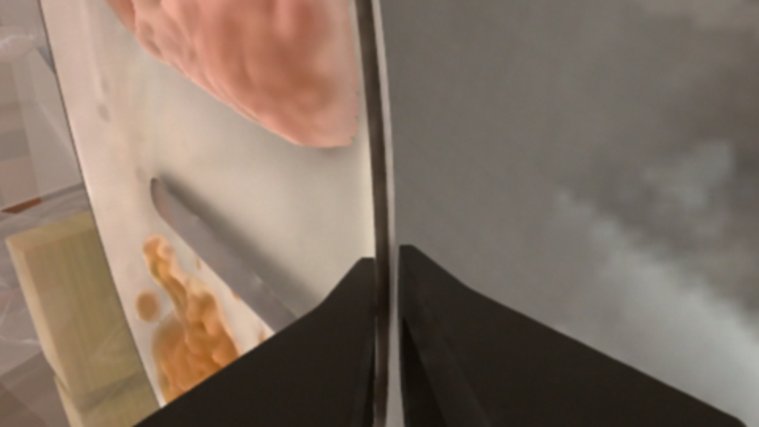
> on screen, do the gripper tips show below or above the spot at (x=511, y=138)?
Below
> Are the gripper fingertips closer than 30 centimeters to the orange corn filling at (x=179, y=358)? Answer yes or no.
Yes
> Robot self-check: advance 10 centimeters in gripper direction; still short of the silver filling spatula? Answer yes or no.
No
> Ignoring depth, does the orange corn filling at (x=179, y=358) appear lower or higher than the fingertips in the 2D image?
Lower
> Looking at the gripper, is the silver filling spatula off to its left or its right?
Left
